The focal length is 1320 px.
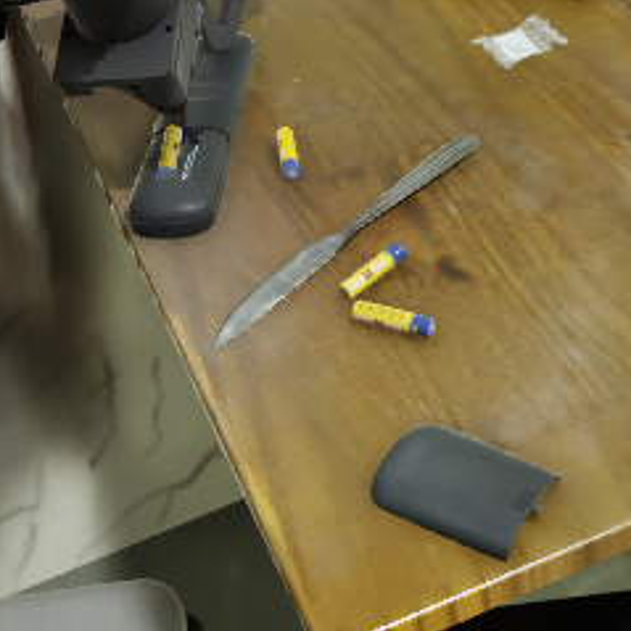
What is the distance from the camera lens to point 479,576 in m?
0.57

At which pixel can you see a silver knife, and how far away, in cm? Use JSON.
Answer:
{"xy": [262, 291], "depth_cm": 71.9}

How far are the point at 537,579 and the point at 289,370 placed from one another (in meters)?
0.17

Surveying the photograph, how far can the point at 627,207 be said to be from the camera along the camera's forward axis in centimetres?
72.7

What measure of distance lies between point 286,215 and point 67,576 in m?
0.92

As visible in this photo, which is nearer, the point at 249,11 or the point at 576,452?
the point at 576,452

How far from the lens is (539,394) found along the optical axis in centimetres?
63.8

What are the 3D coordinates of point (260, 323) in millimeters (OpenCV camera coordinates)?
(-30, 4, 705)

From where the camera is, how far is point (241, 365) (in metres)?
0.68

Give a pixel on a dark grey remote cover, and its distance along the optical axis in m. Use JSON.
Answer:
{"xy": [442, 487], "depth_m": 0.590}

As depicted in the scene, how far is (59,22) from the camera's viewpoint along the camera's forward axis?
972 mm

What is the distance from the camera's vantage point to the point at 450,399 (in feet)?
2.11

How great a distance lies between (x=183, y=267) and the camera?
29.45 inches

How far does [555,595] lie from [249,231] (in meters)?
0.82

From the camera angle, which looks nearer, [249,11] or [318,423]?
[318,423]

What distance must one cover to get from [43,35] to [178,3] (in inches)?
11.18

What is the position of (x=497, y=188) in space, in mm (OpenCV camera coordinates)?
(104, -72, 756)

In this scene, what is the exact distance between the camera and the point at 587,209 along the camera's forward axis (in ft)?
2.40
